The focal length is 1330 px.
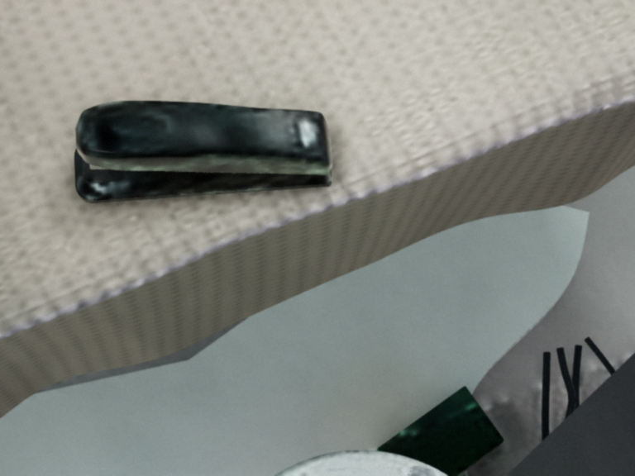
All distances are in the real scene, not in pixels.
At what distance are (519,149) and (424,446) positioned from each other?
0.662 m

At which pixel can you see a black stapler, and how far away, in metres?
[166, 133], 0.594 metres

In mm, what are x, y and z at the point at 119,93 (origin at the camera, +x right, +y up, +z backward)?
(-97, 71, -651)

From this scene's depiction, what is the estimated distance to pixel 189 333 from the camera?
0.745 metres

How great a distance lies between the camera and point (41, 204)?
0.630 metres

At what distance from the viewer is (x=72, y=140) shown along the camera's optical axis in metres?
0.642

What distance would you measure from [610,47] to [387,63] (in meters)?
0.113

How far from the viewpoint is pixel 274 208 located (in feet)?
2.082

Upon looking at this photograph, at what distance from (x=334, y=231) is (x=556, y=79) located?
135mm

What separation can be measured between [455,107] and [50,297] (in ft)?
0.710

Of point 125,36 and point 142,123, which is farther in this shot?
point 125,36

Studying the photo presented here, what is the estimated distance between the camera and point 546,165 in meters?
0.729

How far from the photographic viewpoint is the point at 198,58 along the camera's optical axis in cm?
66.0

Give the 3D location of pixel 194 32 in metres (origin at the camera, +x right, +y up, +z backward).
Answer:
(-0.061, 0.103, -0.664)

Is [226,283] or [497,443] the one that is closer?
[226,283]

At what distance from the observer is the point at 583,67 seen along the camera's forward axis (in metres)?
0.667

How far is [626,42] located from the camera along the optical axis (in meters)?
0.673

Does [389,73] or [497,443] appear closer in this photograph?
[389,73]
